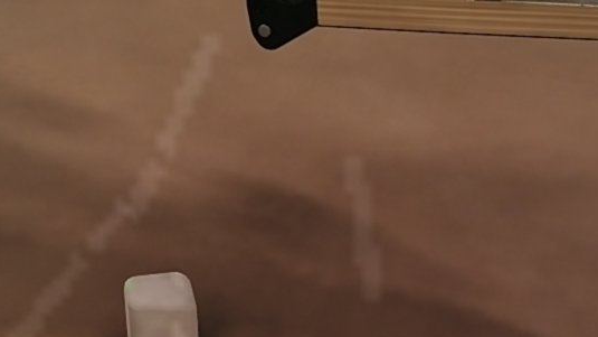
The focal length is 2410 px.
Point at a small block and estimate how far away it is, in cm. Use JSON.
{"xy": [152, 316], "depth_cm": 87.8}
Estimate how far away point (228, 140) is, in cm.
107.2
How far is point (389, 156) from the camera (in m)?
1.051
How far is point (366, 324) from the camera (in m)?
0.914
